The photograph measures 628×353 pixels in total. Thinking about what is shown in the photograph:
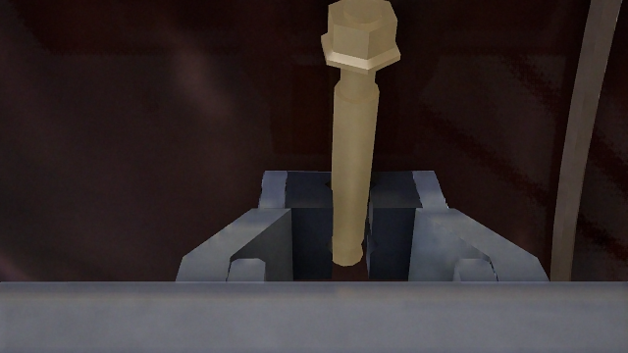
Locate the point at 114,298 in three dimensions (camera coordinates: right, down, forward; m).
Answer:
(-0.026, 0.016, 0.075)

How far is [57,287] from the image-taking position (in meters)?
0.077

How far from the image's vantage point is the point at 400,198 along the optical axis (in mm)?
113

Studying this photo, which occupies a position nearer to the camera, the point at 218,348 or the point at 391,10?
the point at 218,348

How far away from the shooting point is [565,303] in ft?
0.242

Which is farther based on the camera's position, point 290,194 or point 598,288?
point 290,194

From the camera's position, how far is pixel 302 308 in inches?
2.85

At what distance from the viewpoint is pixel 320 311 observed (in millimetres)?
72

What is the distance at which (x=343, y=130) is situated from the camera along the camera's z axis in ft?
0.343

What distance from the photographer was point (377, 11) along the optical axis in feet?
0.294

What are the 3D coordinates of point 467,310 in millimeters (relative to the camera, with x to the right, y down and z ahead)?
(19, 17, 72)

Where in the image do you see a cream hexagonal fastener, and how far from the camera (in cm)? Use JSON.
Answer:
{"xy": [345, 36], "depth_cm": 8.9}

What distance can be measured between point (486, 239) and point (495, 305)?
0.028 metres

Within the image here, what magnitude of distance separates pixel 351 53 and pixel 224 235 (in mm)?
38

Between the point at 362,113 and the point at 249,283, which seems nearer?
the point at 249,283

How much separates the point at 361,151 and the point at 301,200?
0.015m

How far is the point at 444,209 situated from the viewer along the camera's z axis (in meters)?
0.109
